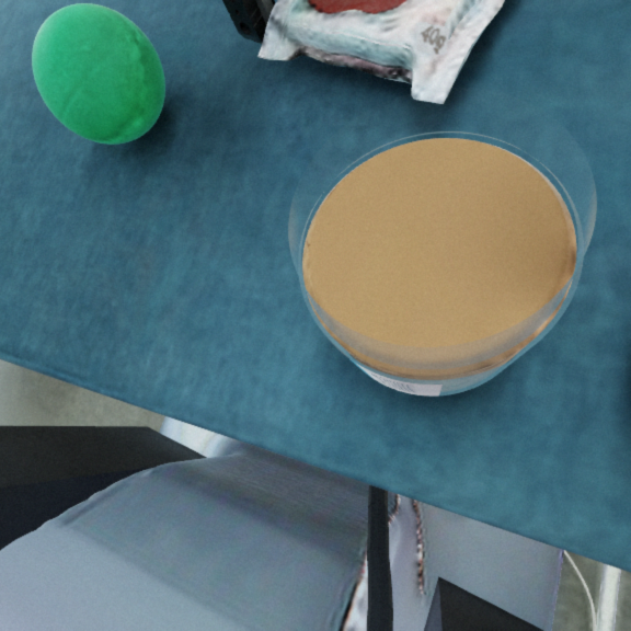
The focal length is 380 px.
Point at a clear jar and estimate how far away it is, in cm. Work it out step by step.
Position in the image: (402, 282)
Endpoints: (354, 118), (535, 344)
Size in the image = sqrt((535 - 354)^2 + (344 - 118)^2) = 290 px
Real size ≈ 6.7 cm
Depth = focal length * real size / size in the image = 380 * 6.7 / 290 = 8.8 cm
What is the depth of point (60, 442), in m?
0.466
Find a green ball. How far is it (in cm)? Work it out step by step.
Position in the image: (89, 44)
Endpoints: (55, 116), (141, 30)
Size in the image = sqrt((141 - 55)^2 + (116 - 30)^2) = 122 px
Real size ≈ 6.0 cm
Depth = focal length * real size / size in the image = 380 * 6.0 / 122 = 18.7 cm
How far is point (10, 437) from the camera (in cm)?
42.5
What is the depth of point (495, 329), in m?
0.084
